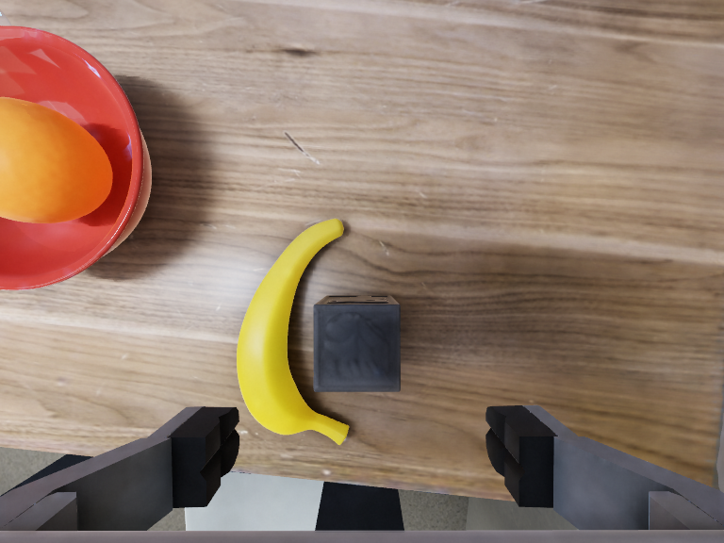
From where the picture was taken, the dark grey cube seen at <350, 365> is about 16.3 cm away.
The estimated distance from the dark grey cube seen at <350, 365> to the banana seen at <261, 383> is 7.0 cm.
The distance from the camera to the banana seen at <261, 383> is 18.4 cm.
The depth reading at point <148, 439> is 6.4 cm.
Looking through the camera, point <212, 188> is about 21.6 cm away.
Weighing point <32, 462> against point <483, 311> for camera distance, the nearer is point <483, 311>.
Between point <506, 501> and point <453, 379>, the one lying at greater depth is point <506, 501>.
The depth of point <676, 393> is 21.6 cm.
